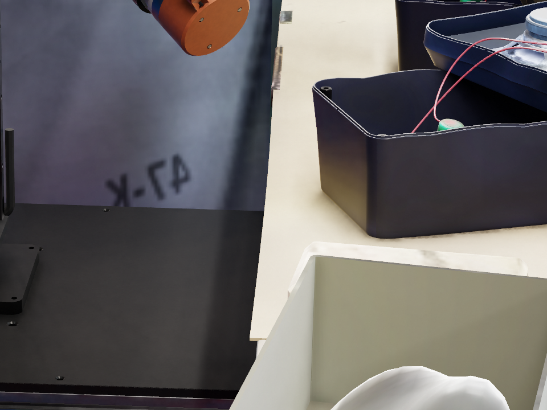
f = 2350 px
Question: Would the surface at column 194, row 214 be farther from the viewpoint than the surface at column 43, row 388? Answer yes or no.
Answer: yes

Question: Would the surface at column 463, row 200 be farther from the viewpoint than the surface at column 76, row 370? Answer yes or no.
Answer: no

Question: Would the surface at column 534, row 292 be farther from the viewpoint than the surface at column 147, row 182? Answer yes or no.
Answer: no

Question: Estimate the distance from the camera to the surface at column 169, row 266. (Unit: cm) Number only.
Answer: 267

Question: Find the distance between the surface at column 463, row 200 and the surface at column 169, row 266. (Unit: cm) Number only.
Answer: 95

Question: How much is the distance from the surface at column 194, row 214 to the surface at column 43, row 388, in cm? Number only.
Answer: 51

